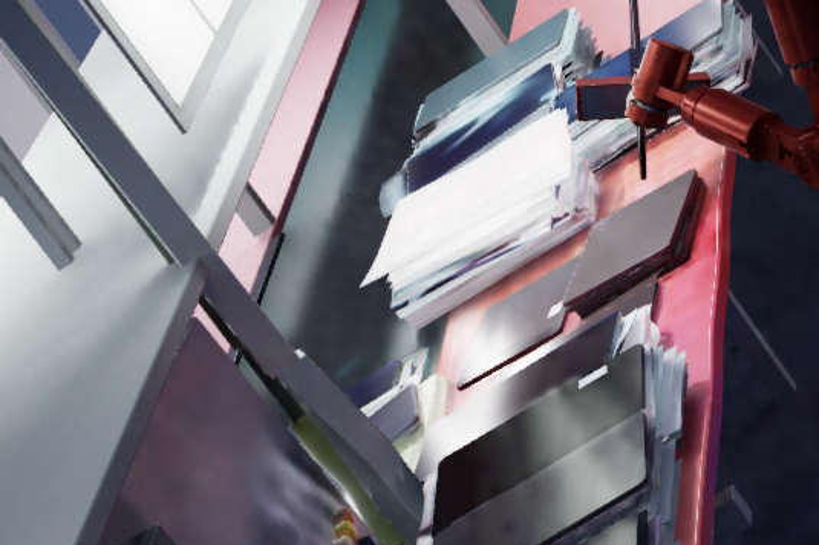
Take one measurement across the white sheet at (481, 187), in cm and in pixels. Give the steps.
True span ~ 30.8 cm
Edge pixels: (381, 244), (570, 138)
Span in pixels = sqrt((570 - 381)**2 + (244 - 138)**2) = 217 px
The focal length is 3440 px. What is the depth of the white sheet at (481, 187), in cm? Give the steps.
Depth = focal length * true span / span in pixels = 3440 * 30.8 / 217 = 488.3 cm
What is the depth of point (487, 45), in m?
5.757
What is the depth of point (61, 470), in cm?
337.4
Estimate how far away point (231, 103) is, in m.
4.478
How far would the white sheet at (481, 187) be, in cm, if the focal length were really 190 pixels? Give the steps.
Depth = focal length * true span / span in pixels = 190 * 30.8 / 217 = 27.0 cm
